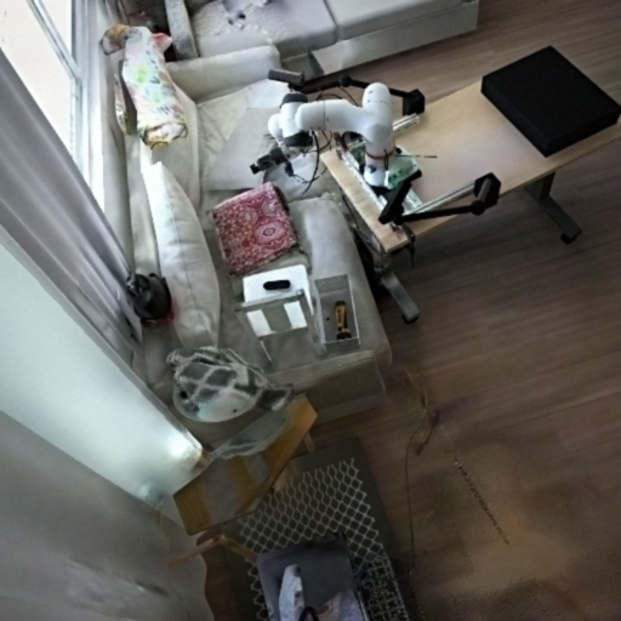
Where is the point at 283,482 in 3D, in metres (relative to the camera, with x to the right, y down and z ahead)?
(-0.124, 0.777, 2.864)

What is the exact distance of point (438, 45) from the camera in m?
4.17

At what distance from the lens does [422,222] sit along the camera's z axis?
255.7 centimetres

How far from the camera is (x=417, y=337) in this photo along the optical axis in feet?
10.30

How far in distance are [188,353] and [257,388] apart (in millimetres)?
305

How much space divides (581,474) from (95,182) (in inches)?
97.02

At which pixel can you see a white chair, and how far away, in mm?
(281, 308), 2358 mm

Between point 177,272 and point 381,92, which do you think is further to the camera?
point 177,272

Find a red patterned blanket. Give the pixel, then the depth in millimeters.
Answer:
[243,237], 2971 millimeters

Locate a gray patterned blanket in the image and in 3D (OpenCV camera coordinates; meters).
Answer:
(232, 383), at (-0.285, 0.267, 2.301)

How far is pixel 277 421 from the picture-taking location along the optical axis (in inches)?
95.79

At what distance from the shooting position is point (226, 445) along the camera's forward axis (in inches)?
94.95

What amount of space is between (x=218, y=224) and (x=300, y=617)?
1.73 metres

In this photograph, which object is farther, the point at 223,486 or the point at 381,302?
the point at 381,302

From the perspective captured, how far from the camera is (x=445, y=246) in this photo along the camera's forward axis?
3383 mm

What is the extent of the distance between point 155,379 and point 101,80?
1.66m

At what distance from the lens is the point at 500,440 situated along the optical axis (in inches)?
111.53

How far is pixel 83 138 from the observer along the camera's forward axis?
2.91m

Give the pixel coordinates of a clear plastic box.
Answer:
[335, 285]

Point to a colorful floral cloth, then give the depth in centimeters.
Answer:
(146, 66), 322.4 centimeters

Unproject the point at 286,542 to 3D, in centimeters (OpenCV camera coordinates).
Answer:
(-10.2, 100.3, 273.1)

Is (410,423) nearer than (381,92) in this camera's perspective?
No
